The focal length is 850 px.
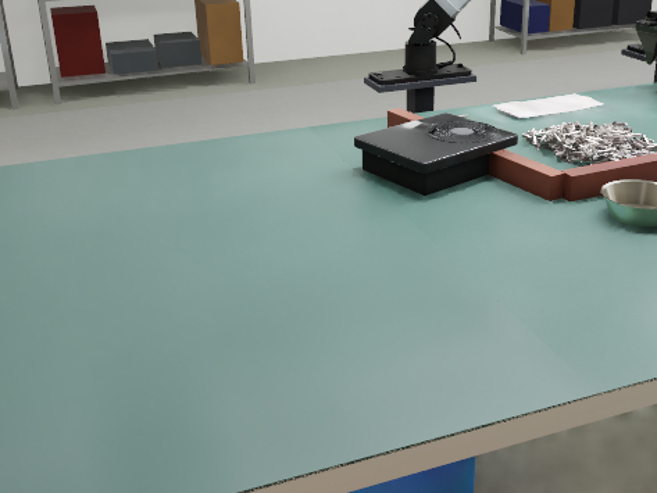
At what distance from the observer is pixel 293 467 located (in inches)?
26.12

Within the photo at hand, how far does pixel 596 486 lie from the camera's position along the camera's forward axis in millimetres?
1680

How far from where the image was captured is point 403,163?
1.15 metres

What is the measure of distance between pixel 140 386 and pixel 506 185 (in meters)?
0.62

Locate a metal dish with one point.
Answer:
[650, 197]

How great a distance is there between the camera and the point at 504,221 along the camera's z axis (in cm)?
106.5

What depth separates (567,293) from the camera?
0.89m

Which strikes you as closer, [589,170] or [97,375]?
[97,375]

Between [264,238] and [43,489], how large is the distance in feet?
1.49

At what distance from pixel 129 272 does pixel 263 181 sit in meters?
0.30

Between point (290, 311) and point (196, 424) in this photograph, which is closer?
point (196, 424)

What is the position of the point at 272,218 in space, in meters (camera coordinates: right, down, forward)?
(-0.071, -0.036, 1.096)

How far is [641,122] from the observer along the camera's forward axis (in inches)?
55.79

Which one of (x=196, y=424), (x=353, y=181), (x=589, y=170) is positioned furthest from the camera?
(x=353, y=181)

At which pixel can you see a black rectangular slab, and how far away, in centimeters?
(421,152), 115.4 centimeters

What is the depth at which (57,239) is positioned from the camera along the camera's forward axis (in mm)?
1059

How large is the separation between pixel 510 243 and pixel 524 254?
33 millimetres

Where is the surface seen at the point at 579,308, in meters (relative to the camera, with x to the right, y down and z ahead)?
(0.259, 0.064, 0.862)

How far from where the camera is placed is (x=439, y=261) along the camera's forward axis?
97.0 centimetres
